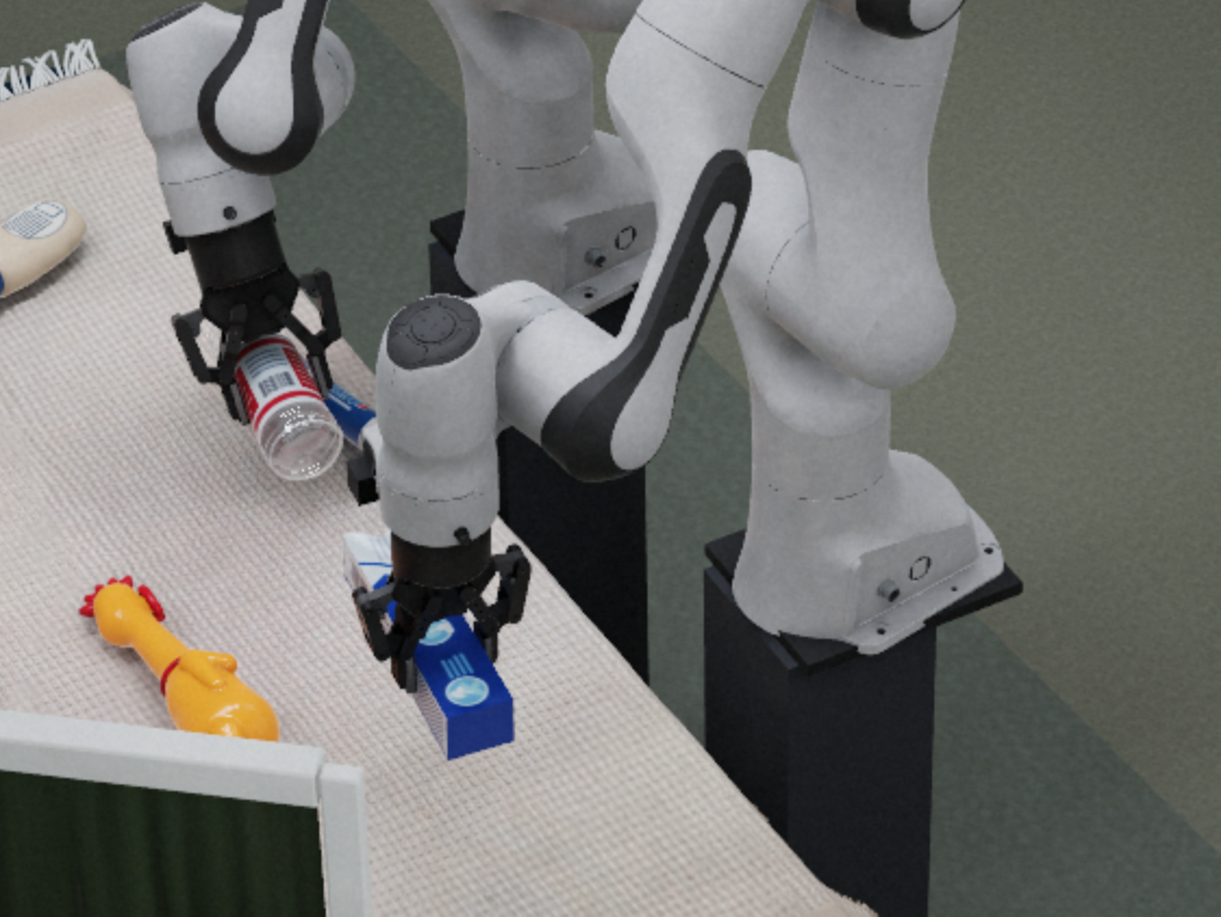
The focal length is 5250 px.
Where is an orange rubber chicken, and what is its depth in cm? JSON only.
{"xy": [200, 692], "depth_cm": 414.1}
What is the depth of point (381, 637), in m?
3.94
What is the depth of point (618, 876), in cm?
406.8
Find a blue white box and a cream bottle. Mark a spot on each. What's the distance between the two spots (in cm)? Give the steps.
Blue white box: pixel (455, 683), depth: about 395.4 cm
Cream bottle: pixel (31, 255), depth: about 462.1 cm
Difference in the image plane: about 51.1 cm
Depth difference = 462.1 - 395.4 = 66.7 cm
Total distance = sqrt(difference in the image plane^2 + depth difference^2) = sqrt(51.1^2 + 66.7^2) = 84.0 cm
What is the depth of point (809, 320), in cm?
403.5
